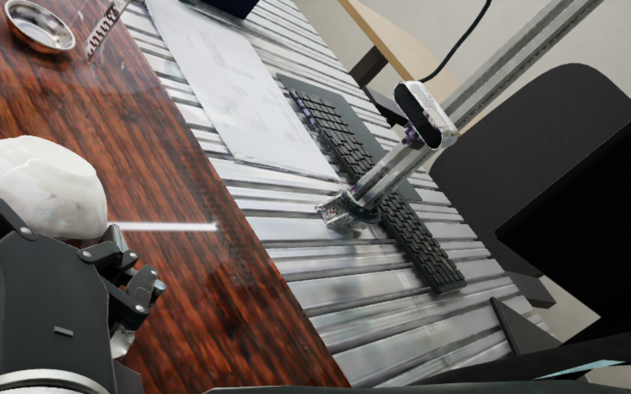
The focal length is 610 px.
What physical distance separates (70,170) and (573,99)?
59.20 inches

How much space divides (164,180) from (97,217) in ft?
0.517

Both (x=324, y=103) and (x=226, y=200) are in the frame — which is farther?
(x=324, y=103)

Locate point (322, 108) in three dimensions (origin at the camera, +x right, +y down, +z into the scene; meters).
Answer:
(0.011, -0.136, 0.945)

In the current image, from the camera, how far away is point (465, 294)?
88.4 centimetres

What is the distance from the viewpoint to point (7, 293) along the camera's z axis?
0.844 feet

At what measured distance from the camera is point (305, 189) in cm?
75.1

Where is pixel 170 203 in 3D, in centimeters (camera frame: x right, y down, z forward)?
(-12.6, 0.5, 53.2)

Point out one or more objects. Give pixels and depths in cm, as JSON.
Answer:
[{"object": "white printed paper sheet", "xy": [200, 49], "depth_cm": 80.9}, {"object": "small steel dish", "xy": [20, 16], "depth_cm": 56.2}, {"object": "black keyboard", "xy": [445, 272], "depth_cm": 83.0}]

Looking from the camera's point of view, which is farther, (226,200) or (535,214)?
(535,214)

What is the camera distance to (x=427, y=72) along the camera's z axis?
7.180 ft

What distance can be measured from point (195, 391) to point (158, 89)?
0.359m

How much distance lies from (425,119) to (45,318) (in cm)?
45.6

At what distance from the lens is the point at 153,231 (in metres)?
0.489

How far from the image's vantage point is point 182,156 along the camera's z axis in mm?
599

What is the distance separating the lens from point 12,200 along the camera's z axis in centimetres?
35.4

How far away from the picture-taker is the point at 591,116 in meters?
1.578

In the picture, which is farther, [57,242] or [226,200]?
[226,200]
